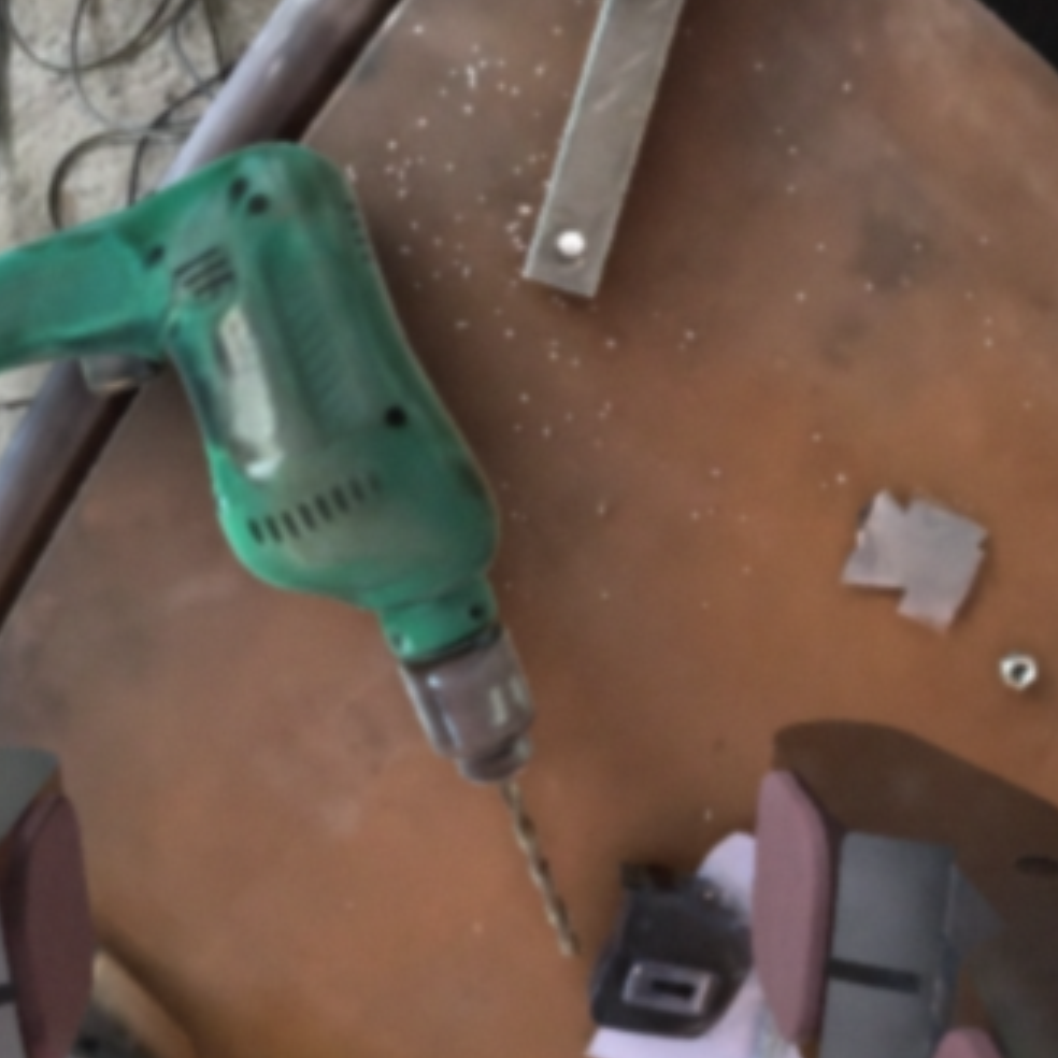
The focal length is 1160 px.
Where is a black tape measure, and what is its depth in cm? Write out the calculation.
Location: (704, 949)
Edge pixels: (605, 938), (747, 979)
Apparent size = √((747 - 605)² + (979 - 938)²) = 148 px
Actual size ≈ 6.5 cm
Distance = focal length × actual size / apparent size = 1160 × 6.5 / 148 = 50.9 cm
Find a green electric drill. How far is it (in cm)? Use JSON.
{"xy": [279, 362], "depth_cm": 36.5}
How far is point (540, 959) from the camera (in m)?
0.515
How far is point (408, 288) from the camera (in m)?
0.414
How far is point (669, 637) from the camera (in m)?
0.452
